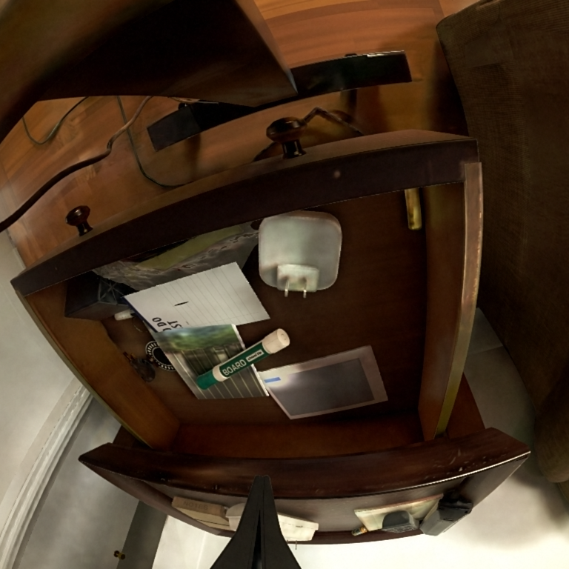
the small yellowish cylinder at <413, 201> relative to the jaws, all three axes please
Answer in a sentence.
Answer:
Your fingertips get to the small yellowish cylinder at <413, 201> if you move the hand 9.9cm right, 11.6cm up and 10.9cm forward.
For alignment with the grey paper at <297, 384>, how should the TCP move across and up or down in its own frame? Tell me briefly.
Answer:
You'd move 2.6cm right and 7.7cm down.
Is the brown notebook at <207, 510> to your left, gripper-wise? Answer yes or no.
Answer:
Yes.
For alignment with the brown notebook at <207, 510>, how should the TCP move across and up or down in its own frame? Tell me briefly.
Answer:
Go 9.9cm left and 29.3cm down.
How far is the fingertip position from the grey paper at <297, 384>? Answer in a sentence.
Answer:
The grey paper at <297, 384> is located 20.6cm from the end effector's fingertips.
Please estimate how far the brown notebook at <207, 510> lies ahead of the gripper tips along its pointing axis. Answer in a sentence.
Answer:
Along the gripper's pointing direction, the brown notebook at <207, 510> lies ahead of the fingertips by 14.6cm.
